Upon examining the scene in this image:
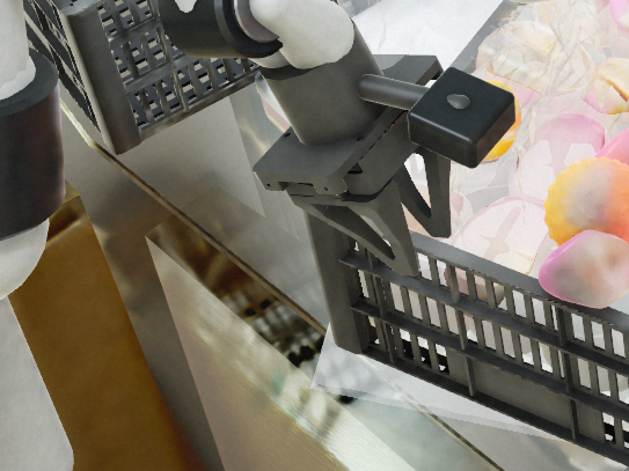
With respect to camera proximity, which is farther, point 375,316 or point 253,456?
point 253,456

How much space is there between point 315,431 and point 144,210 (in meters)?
0.828

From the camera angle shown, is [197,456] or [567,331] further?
[197,456]

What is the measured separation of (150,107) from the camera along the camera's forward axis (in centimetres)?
185.8

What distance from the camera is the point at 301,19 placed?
52.32 inches

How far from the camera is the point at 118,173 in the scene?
2973 mm

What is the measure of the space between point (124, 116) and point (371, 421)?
35.2 cm

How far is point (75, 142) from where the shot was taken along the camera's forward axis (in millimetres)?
3021

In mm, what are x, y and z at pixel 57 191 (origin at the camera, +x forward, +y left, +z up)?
(1155, 113, 19)

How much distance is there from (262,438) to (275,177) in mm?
905

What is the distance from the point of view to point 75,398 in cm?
234.4

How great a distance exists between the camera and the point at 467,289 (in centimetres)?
153.9

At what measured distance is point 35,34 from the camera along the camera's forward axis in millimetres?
1963

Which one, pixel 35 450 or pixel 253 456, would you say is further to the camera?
pixel 253 456

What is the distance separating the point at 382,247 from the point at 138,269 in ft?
4.732

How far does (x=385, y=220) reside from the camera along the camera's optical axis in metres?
1.394

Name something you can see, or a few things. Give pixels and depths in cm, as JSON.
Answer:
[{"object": "black crate", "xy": [557, 412], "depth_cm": 157.1}]

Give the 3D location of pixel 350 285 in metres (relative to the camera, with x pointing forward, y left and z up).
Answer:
(1.597, -0.022, -0.030)
